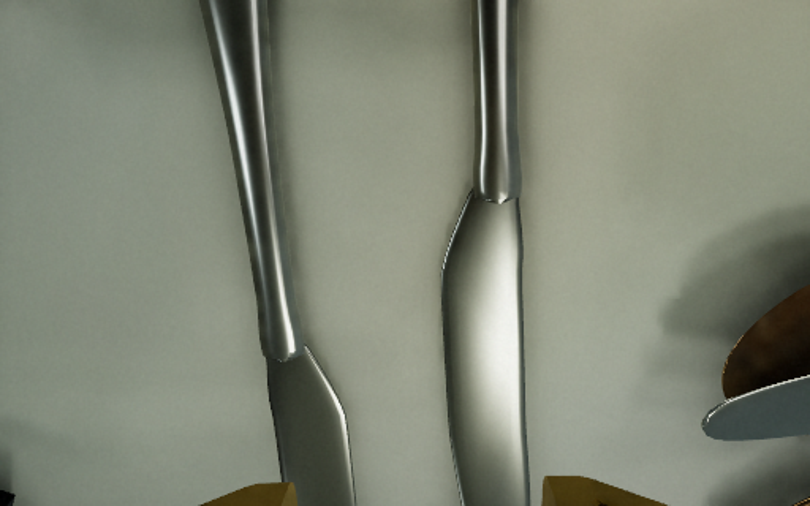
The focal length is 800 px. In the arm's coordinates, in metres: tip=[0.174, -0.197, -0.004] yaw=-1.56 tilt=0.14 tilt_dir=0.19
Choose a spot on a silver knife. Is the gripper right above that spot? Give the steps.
Silver knife: pixel (318, 446)
Spot straight below the gripper: (428, 240)
Offset right in the picture ≈ -0.029 m
Offset up in the picture ≈ -0.053 m
Picture right, in the arm's axes = (cos(yaw), sin(yaw)) = (cos(-1.56), sin(-1.56)) = (0.011, -1.000)
Picture up, in the arm's axes = (-sin(yaw), cos(yaw)) = (1.000, 0.011)
Move = offset right × picture right + offset up × picture up = -0.029 × (0.011, -1.000) + (-0.053) × (1.000, 0.011) = (-0.053, 0.028) m
Target = tip + move = (0.174, -0.197) + (-0.053, 0.028) = (0.121, -0.169) m
Distance to move = √((-0.053)² + 0.028²) = 0.060 m
Lined up (within 0.02 m)? 0.060 ≥ 0.02, so no
